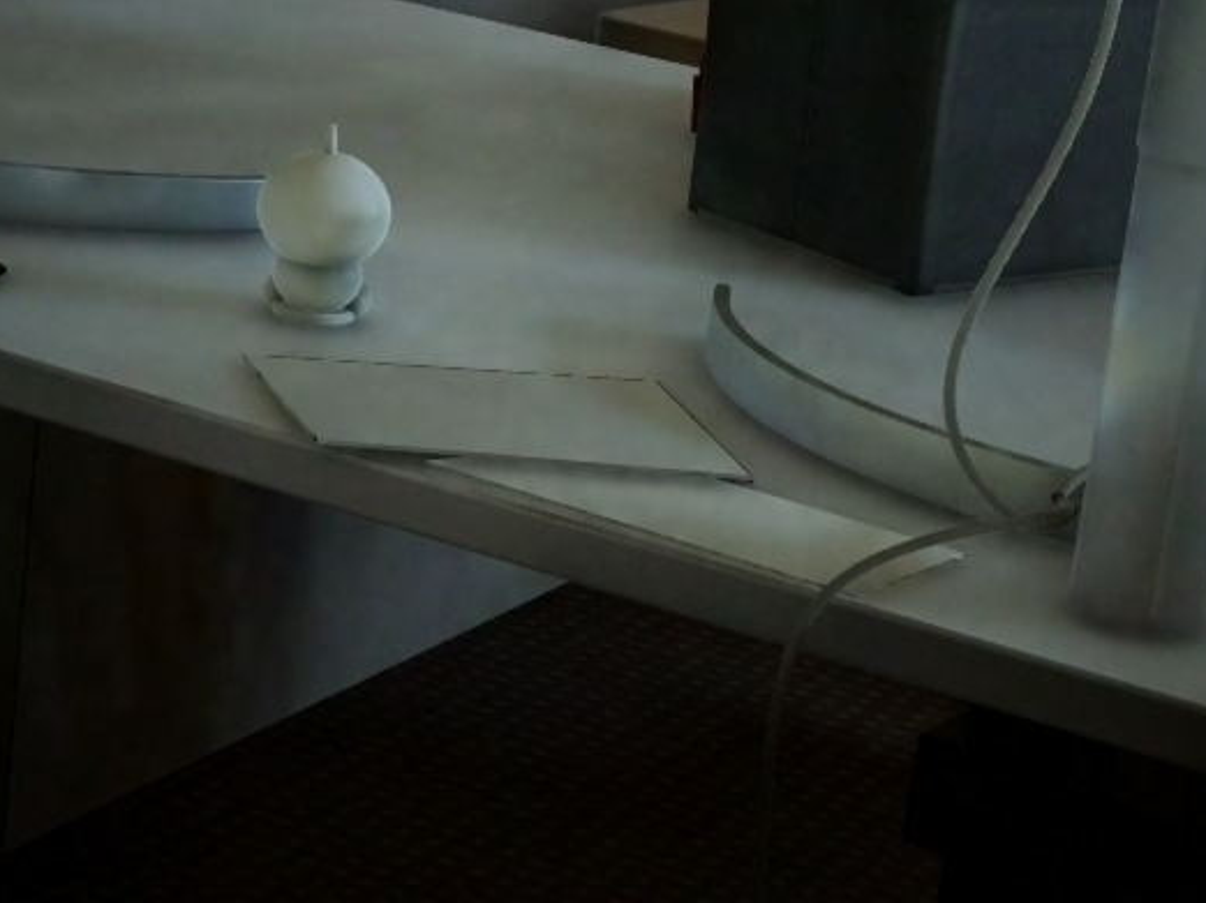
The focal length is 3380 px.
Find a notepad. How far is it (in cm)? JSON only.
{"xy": [352, 396], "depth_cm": 111.6}
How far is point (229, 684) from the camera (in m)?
2.84
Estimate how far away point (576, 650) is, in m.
3.22
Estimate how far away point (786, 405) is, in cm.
114.6
